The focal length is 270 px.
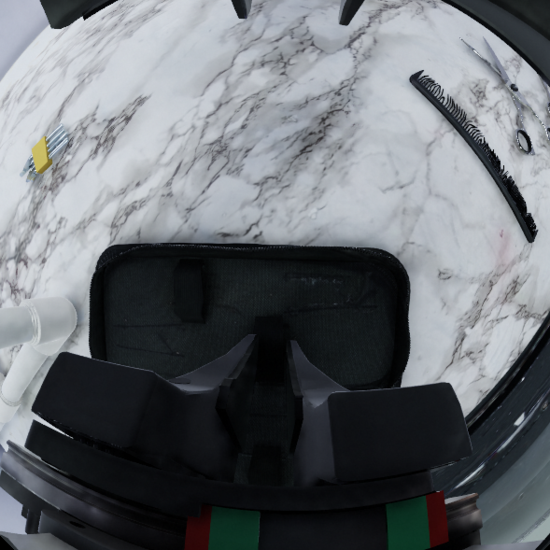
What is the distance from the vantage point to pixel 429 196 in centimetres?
16.0

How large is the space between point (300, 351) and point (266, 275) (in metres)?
0.054

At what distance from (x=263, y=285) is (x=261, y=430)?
0.295 ft

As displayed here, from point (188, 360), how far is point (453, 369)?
19.4cm

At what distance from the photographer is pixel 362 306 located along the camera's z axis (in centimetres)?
15.5

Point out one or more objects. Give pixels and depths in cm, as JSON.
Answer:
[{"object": "silver scissors", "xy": [515, 99], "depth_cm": 14.3}, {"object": "black comb", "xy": [489, 158], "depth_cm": 15.1}, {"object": "yellow hex key holder", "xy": [45, 156], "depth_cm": 16.3}]

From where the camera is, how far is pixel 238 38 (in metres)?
0.158

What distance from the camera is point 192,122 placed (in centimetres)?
16.4

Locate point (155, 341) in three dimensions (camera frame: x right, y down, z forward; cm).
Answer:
(-7.9, 4.4, 16.2)

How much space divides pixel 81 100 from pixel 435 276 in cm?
33.8

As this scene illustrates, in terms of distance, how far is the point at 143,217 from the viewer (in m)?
0.170

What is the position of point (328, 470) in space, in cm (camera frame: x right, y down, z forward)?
(0.7, 2.7, 2.9)

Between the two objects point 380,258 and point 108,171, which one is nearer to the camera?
point 380,258

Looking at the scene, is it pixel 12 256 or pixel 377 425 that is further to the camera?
pixel 12 256

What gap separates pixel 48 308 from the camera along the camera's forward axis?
0.452 feet

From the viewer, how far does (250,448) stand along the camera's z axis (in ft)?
0.451

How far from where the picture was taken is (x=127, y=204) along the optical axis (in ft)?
0.557

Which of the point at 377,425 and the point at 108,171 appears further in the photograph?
the point at 108,171
